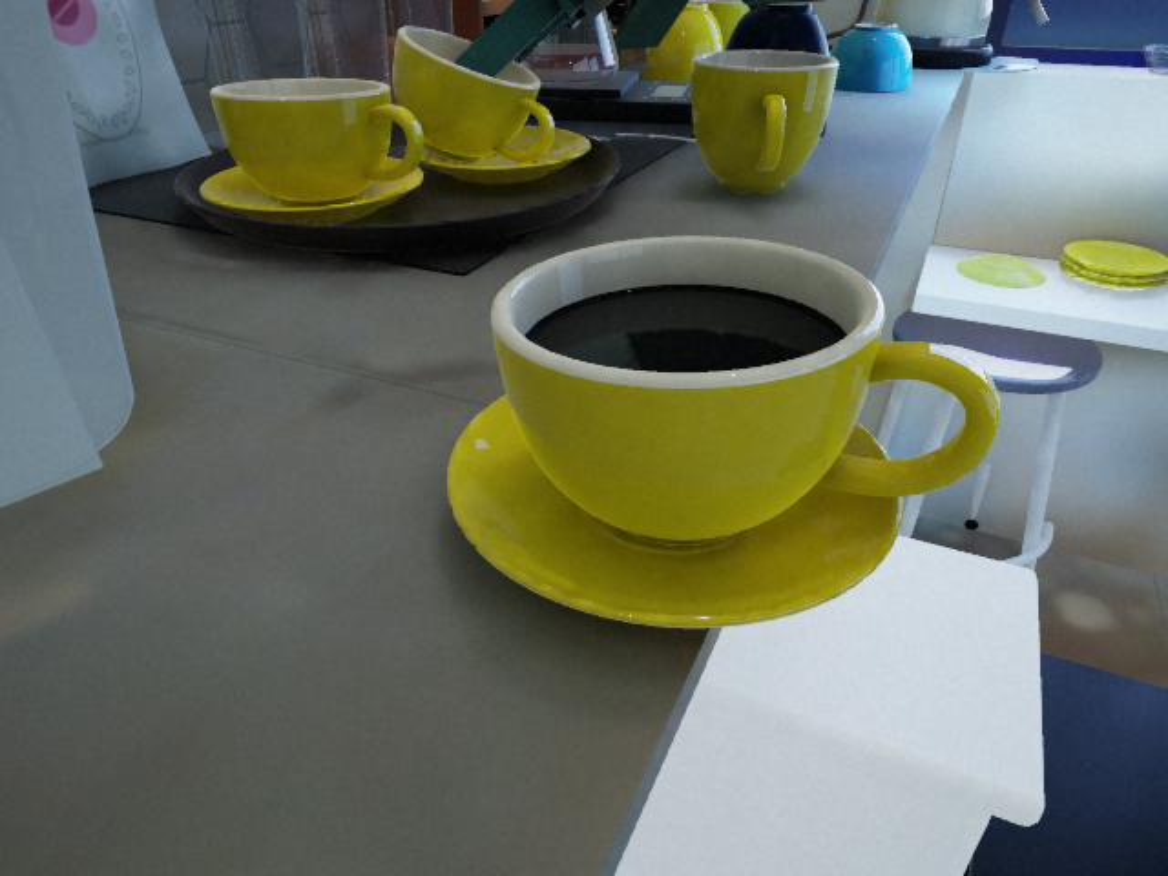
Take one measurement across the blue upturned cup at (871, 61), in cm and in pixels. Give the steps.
Physical size ≈ 7.1 cm
Endpoints: (871, 24), (871, 93)
Size in pixels = 93 - 24 = 69 px
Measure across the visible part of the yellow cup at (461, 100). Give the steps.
Physical size ≈ 10.8 cm
Endpoints: (392, 77), (554, 131)
Size in pixels = sqrt((554 - 392)^2 + (131 - 77)^2) = 171 px
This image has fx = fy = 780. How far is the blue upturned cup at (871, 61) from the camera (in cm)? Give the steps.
Distance = focal length * physical size / size in pixels = 780 * 7.1 / 69 = 80.3 cm
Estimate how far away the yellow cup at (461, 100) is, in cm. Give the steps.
Distance = focal length * physical size / size in pixels = 780 * 10.8 / 171 = 49.3 cm
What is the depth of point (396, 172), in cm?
42.6
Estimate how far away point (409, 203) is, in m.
0.476
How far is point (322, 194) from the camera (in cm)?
43.0
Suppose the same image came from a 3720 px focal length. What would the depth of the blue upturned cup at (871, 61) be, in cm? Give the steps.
Distance = focal length * physical size / size in pixels = 3720 * 7.1 / 69 = 382.8 cm
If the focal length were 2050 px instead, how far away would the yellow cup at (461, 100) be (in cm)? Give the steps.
Distance = focal length * physical size / size in pixels = 2050 * 10.8 / 171 = 129.5 cm
